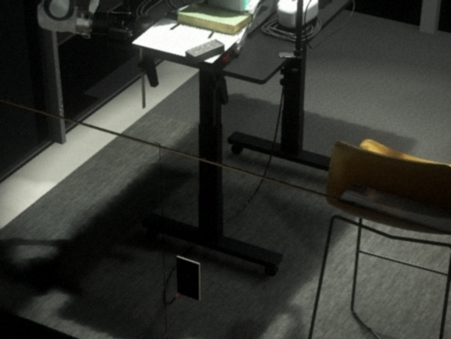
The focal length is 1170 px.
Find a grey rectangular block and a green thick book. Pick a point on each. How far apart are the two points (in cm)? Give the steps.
Grey rectangular block: at (199, 52), depth ≈ 369.6 cm
Green thick book: at (214, 20), depth ≈ 385.0 cm
Offset across the image ≈ 14.1 cm
Depth offset = 385.0 − 369.6 = 15.4 cm
Total distance = √(offset across the image² + depth offset²) = √(14.1² + 15.4²) = 20.9 cm
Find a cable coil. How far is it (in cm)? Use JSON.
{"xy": [273, 34], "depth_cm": 395.1}
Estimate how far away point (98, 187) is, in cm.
491.3
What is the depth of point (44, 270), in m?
4.443
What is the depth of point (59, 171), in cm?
501.1
